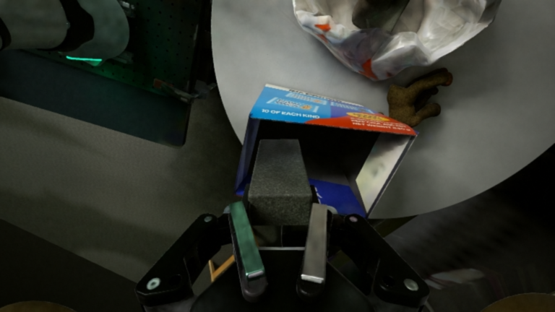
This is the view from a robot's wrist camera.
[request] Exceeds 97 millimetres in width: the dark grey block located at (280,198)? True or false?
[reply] false
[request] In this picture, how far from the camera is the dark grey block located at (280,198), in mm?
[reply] approximately 162 millimetres
